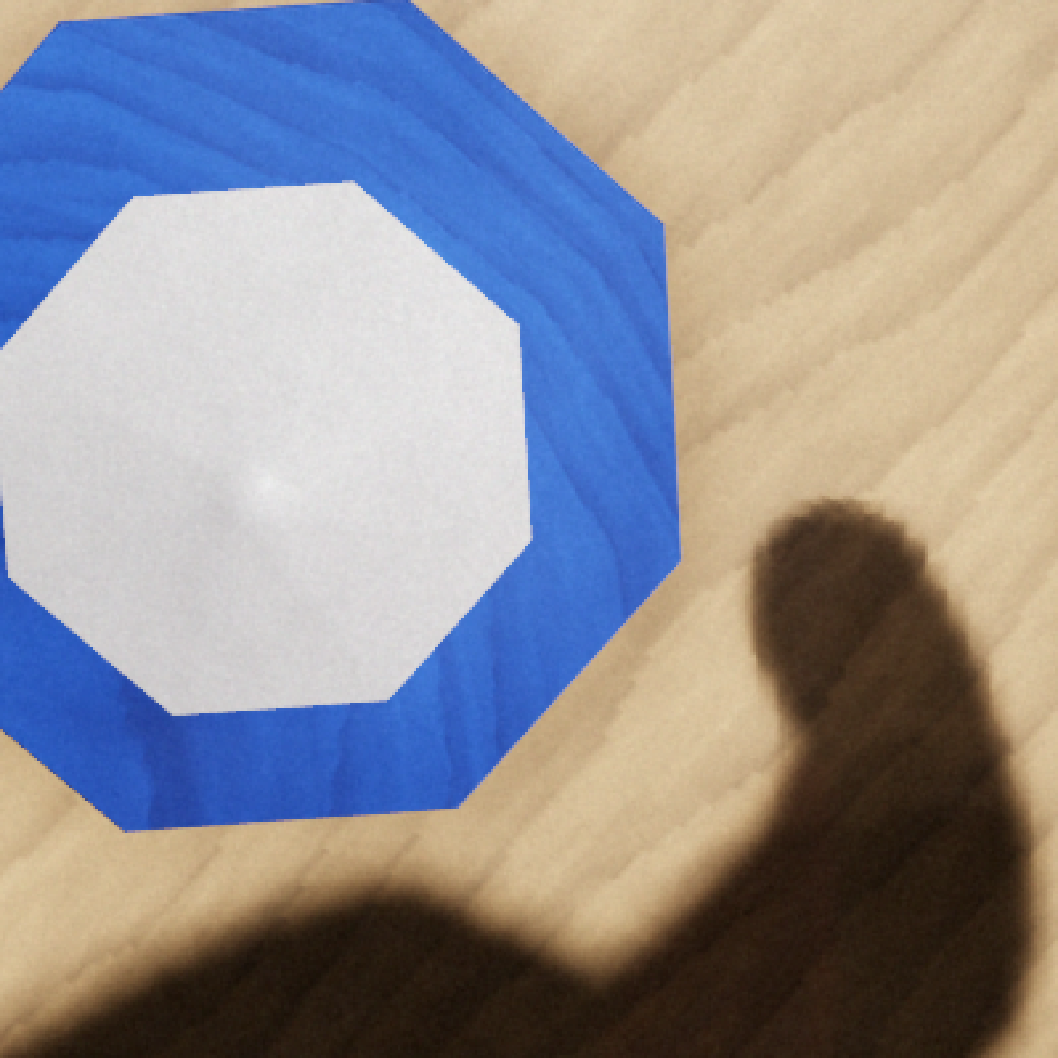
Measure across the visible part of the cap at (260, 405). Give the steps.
Real span ≈ 3.7 cm
Opposite edges: (232, 8), (290, 821)
Span in pixels = √((290 - 232)² + (821 - 8)²) = 815 px
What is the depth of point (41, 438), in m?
0.100
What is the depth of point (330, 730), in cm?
10.5
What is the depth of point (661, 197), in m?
0.129
